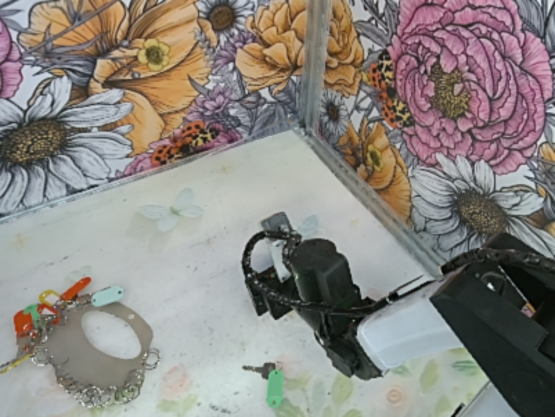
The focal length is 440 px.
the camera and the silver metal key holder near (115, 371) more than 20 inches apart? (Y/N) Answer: Y
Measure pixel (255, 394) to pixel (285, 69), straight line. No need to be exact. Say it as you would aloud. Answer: twenty-six inches
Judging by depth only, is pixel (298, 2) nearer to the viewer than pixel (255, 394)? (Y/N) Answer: N
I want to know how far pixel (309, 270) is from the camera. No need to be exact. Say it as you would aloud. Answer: twenty-one inches
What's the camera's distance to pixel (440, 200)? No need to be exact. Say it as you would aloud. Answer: thirty-three inches
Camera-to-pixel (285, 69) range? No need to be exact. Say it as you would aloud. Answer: forty inches
